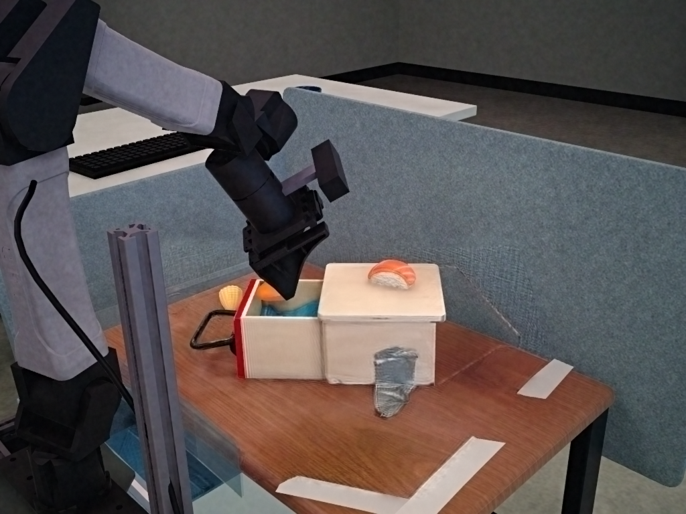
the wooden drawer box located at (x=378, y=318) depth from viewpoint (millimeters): 858
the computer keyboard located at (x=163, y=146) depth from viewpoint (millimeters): 1642
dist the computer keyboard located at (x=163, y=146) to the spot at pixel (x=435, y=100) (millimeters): 837
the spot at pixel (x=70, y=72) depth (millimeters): 558
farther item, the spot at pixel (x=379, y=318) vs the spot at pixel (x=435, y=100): spot at pixel (x=435, y=100)
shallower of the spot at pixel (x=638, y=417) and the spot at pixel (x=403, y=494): spot at pixel (x=403, y=494)
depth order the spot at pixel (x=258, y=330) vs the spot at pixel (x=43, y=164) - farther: spot at pixel (x=258, y=330)
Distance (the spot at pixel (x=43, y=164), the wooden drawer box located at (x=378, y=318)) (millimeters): 422
